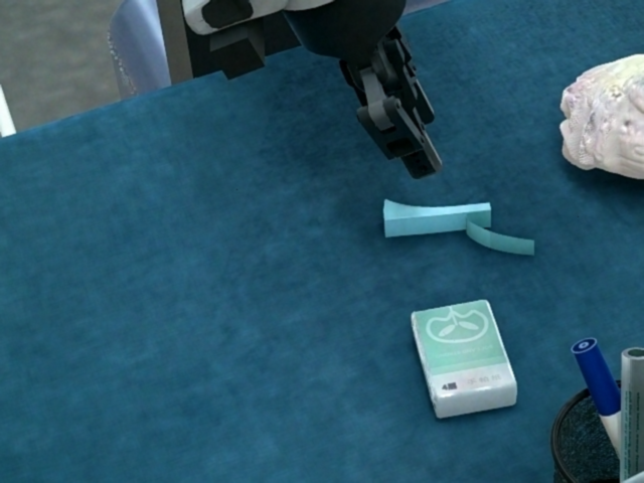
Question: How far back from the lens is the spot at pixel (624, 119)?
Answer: roughly 108.1 centimetres

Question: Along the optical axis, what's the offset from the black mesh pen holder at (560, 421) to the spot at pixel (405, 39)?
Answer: roughly 15.8 centimetres

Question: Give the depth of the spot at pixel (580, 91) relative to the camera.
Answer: roughly 111.2 centimetres

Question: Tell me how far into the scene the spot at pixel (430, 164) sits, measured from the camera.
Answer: roughly 103.3 centimetres

